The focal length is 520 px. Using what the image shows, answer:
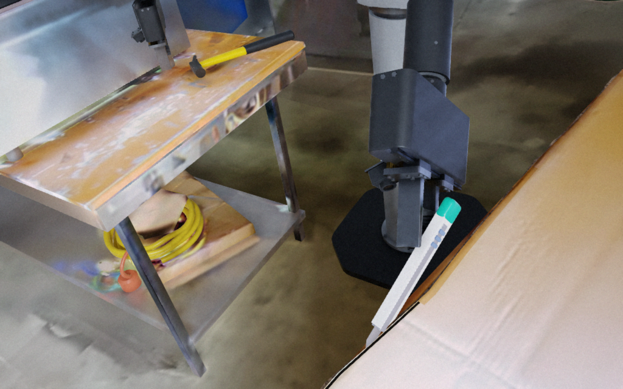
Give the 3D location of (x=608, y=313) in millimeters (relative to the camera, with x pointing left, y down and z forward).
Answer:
(-271, 109, 473)

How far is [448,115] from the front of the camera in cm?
51.6

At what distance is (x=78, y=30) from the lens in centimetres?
115.7

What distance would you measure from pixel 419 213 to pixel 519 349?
0.15m

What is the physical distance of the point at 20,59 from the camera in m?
1.08

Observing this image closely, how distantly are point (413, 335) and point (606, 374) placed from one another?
0.526 feet

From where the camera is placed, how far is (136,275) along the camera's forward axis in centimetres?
163.7

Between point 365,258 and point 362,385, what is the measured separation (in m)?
1.30

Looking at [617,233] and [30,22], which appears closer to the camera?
[617,233]

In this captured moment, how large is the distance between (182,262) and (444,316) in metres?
1.28

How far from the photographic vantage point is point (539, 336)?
0.47 metres

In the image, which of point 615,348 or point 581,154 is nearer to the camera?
point 615,348

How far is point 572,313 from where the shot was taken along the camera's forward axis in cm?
47.8

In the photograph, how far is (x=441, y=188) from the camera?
520 mm

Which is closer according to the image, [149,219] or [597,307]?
[597,307]

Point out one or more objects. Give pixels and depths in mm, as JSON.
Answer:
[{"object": "yellow hose coil", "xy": [187, 231], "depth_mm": 1689}, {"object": "utility knife", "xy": [410, 270], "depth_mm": 478}, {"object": "yellow handled hammer", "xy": [207, 62], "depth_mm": 1378}, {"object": "orange-red rounded fitting", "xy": [128, 276], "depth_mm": 1612}]

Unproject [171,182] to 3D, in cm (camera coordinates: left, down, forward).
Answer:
(54.4, -4.8, 200.4)

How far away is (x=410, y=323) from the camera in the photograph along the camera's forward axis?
496 millimetres
